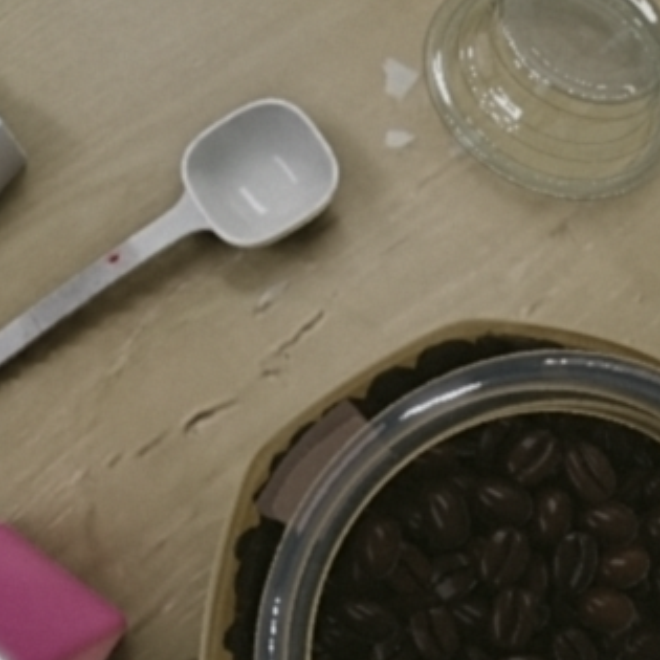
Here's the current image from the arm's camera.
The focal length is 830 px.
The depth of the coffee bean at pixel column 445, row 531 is one hundred twenty-five millimetres.
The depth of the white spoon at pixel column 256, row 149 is two hundred seventy-two millimetres.
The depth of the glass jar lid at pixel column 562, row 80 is two hundred thirty-nine millimetres.
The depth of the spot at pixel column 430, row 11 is two hundred ninety-four millimetres.
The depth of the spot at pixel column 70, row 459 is two hundred fifty-two millimetres.
